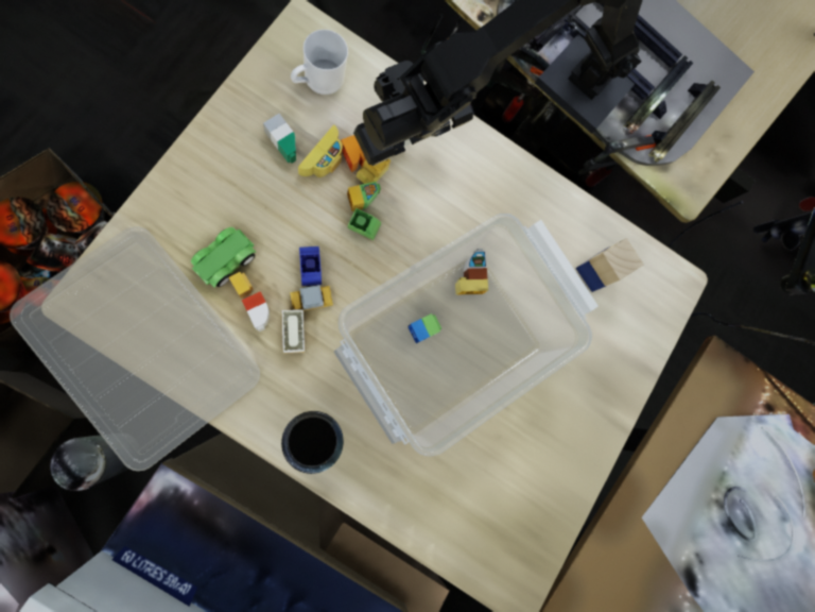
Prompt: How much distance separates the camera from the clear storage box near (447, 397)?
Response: About 0.987 m

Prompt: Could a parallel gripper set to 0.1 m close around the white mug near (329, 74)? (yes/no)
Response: Yes

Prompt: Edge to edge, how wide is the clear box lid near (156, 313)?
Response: About 0.321 m

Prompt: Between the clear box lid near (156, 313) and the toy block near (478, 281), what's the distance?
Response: About 0.510 m

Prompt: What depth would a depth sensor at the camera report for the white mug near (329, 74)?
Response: About 0.979 m

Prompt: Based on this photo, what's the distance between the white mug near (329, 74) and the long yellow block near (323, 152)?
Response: About 0.123 m

